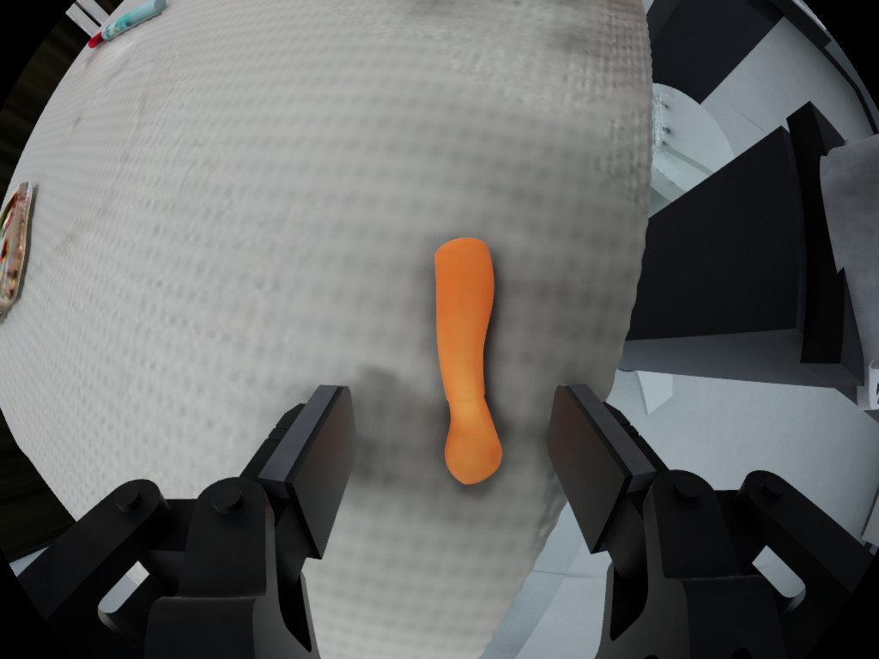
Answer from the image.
From the tips of the fingers, how far is it to pixel x=801, y=279?
=> 19.4 cm.
From the tips of the fingers, how far is it to pixel x=609, y=165?
=> 10.8 cm.
From the tips of the fingers, how far is it to pixel x=407, y=372?
=> 2.9 cm.
